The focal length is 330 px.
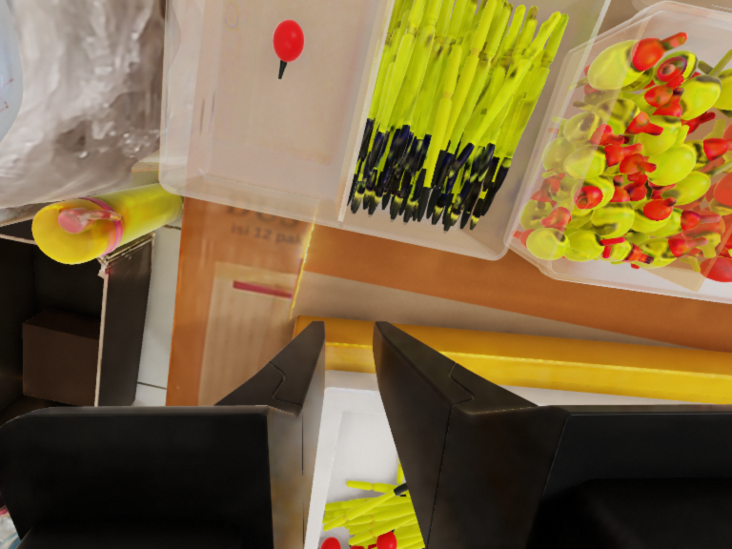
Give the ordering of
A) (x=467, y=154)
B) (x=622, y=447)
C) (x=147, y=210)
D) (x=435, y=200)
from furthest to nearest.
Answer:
(x=147, y=210), (x=435, y=200), (x=467, y=154), (x=622, y=447)

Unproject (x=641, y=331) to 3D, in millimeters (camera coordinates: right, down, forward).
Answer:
(150, 32, 206)

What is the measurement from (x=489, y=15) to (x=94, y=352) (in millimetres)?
609

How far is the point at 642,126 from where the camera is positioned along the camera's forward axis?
0.450 ft

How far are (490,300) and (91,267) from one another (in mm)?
569

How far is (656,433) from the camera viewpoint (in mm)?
39

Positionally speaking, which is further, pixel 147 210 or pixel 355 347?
pixel 147 210

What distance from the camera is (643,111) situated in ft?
0.47

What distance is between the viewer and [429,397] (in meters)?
0.07

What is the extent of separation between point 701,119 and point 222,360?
0.792 ft

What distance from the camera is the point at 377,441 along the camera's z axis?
0.599ft

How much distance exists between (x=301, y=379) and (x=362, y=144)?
0.313 feet

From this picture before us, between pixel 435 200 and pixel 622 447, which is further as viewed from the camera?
pixel 435 200

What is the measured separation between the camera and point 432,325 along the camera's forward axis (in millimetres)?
186

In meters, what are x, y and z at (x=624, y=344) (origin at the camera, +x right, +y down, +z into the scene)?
(0.140, 0.039, 0.204)

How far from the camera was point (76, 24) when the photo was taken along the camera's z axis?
0.13 m

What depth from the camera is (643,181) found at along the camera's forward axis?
0.15 metres

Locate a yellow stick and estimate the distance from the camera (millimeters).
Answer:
(438, 44), 117 millimeters
